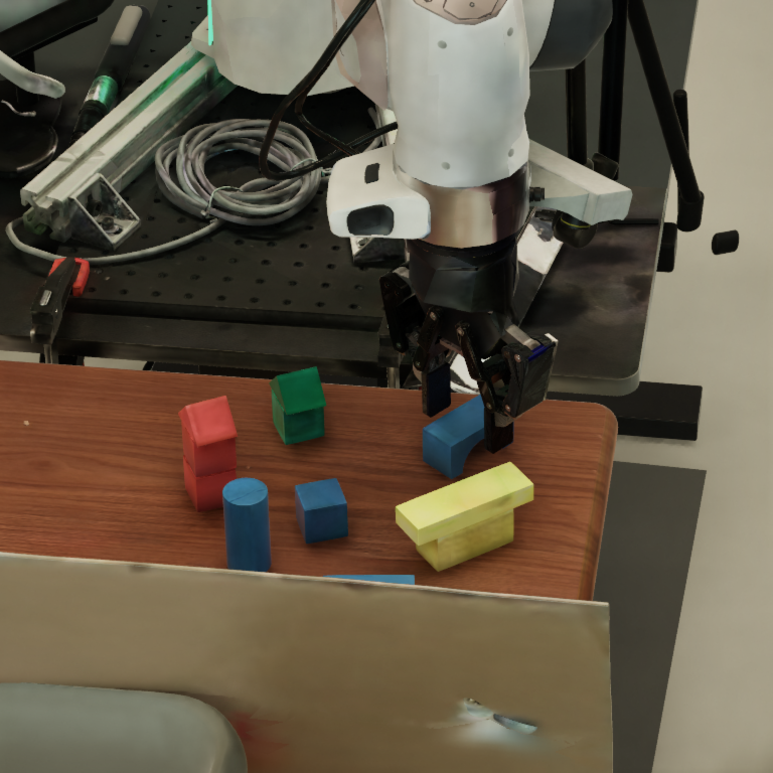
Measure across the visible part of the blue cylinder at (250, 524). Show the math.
Real size ~ 2.9 cm
Endpoints: (224, 526), (269, 524)
Size in pixels = sqrt((269 - 224)**2 + (526 - 524)**2) = 45 px
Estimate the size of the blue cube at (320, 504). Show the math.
Real size ~ 4.0 cm
Endpoints: (316, 481), (327, 540)
Size in pixels = sqrt((327 - 316)**2 + (540 - 481)**2) = 60 px
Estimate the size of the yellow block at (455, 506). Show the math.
Real size ~ 9.2 cm
Endpoints: (401, 528), (527, 478)
Size in pixels = sqrt((527 - 401)**2 + (528 - 478)**2) = 136 px
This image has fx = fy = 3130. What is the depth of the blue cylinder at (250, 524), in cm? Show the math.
Distance = focal length * real size / size in pixels = 3130 * 2.9 / 45 = 201.7 cm
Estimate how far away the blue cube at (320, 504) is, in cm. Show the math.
Distance = focal length * real size / size in pixels = 3130 * 4.0 / 60 = 208.7 cm
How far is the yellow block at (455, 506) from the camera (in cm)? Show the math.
Distance = focal length * real size / size in pixels = 3130 * 9.2 / 136 = 211.7 cm
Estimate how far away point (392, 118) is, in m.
2.50
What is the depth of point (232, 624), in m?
1.86
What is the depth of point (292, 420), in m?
2.16
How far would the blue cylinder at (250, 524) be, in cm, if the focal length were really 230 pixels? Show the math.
Distance = focal length * real size / size in pixels = 230 * 2.9 / 45 = 14.8 cm
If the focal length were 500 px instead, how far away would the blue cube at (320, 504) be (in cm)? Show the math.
Distance = focal length * real size / size in pixels = 500 * 4.0 / 60 = 33.3 cm
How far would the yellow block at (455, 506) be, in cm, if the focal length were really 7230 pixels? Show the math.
Distance = focal length * real size / size in pixels = 7230 * 9.2 / 136 = 489.1 cm
